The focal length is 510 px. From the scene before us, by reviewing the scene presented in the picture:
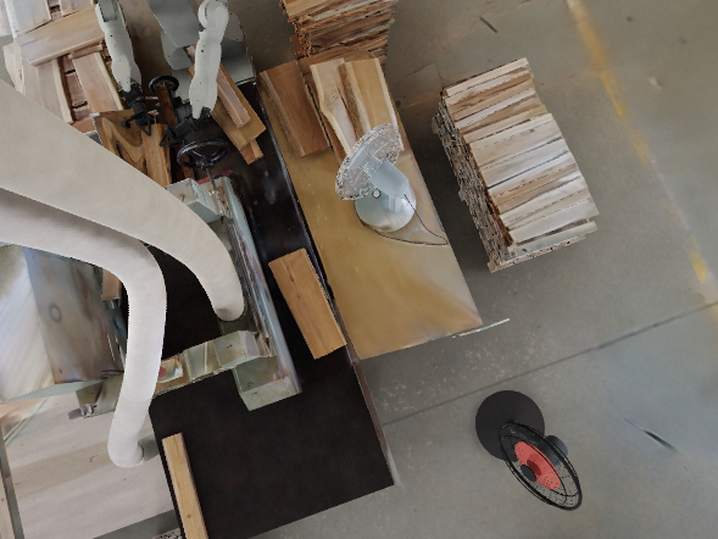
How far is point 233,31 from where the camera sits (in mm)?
3016

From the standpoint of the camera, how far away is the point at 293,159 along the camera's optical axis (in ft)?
7.689

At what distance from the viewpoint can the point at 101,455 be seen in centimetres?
287.8

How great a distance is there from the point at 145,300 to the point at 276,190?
3.325 feet

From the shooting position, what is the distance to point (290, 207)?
2293 millimetres

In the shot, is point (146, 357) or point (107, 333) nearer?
point (146, 357)

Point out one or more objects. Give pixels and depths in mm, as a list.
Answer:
- brown plank [295,285]: 2213 mm
- narrow tan plank [183,488]: 2081 mm
- fan [387,183]: 1886 mm

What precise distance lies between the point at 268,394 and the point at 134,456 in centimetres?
57.4

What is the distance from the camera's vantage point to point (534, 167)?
8.964ft

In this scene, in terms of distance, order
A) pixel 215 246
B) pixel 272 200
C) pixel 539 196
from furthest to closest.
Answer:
pixel 539 196, pixel 272 200, pixel 215 246

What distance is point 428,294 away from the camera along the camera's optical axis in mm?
2235

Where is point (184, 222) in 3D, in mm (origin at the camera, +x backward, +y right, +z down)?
(-1122, -390, -105)

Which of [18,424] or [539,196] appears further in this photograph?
[18,424]

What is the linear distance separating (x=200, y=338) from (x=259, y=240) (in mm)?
498

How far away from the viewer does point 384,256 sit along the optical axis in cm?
226.4

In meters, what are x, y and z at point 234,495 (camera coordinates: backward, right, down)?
(-2.096, -0.515, 0.935)

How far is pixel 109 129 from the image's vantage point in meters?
2.273

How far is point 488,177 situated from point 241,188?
4.282ft
